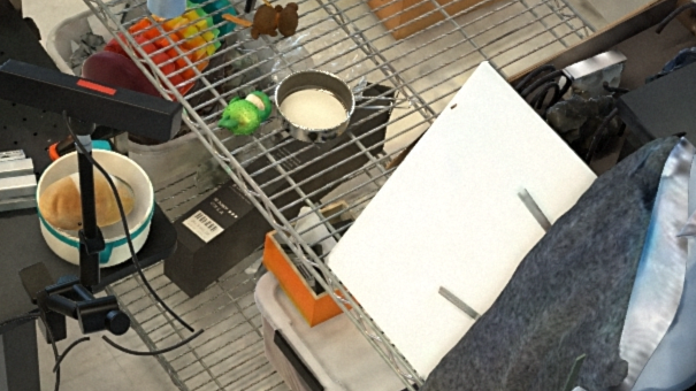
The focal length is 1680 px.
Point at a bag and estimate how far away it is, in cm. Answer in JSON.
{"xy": [678, 324], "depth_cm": 159.1}
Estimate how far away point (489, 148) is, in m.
1.793
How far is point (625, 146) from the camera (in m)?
1.782
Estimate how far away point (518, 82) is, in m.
1.849
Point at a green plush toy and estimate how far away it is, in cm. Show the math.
Pixel: (249, 113)
Edge pixels: (229, 131), (264, 93)
Size in the image = sqrt((264 - 229)^2 + (131 - 93)^2) = 52 px
True size ≈ 6.3 cm
Depth = focal length * true size / size in the image = 1680 * 6.3 / 52 = 203.5 cm
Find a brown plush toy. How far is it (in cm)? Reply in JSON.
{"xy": [265, 20], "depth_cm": 208.8}
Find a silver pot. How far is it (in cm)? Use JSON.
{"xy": [299, 107], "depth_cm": 204.2}
